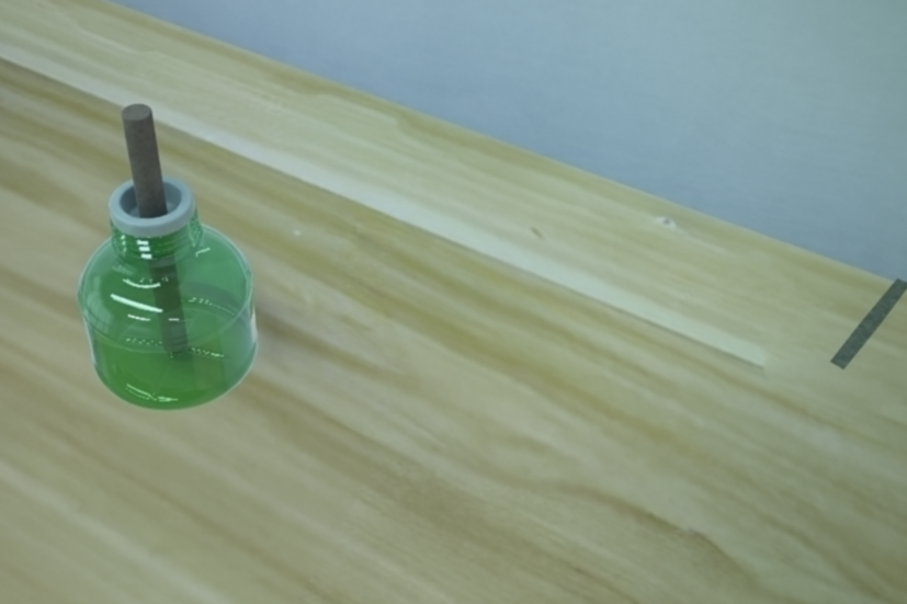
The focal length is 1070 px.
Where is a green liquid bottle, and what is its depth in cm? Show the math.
Location: (157, 354)
Edges: (81, 275), (229, 239)
Span in pixels = sqrt((229 - 81)^2 + (275 - 239)^2) = 152 px
Real span ≈ 4.0 cm
Distance from the camera = focal length * real span / span in pixels = 1070 * 4.0 / 152 = 28.2 cm
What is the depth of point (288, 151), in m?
0.382
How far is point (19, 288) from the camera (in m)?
0.329
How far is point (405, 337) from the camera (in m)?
0.315
